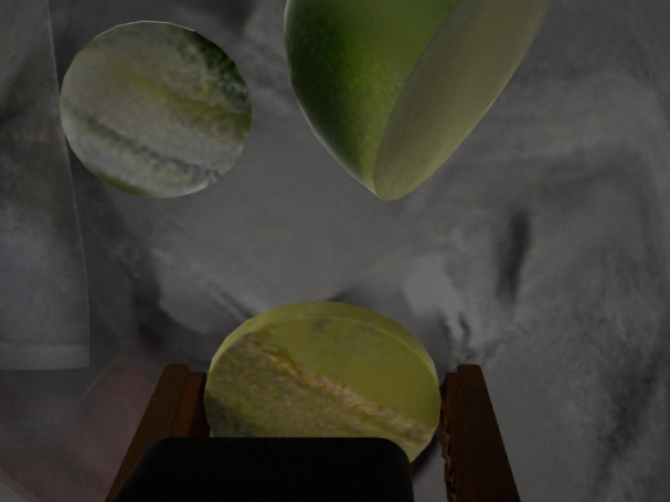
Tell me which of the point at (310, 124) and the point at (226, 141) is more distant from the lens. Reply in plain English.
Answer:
It's the point at (226, 141).
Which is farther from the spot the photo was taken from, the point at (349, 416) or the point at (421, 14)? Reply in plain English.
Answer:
It's the point at (349, 416).
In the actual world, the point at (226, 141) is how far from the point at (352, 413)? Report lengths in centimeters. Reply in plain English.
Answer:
The distance is about 6.1cm.
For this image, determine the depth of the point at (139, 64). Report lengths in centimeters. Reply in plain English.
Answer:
Roughly 14.9cm from the viewpoint.
